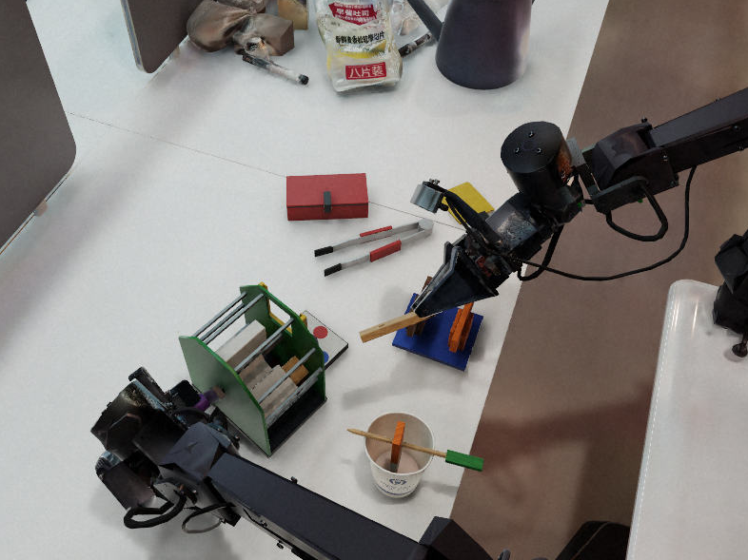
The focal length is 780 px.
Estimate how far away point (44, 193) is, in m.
1.15
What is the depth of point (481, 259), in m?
0.75
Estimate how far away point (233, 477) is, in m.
0.61
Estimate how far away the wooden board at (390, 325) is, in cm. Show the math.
Real size ≈ 6.1 cm
Edge pixels: (360, 337), (416, 316)
Size in the image = sqrt((416 - 360)^2 + (337 - 316)^2) = 60 px
Distance from the camera = focal length * real size / size in the image = 780 * 6.1 / 60 = 79.3 cm
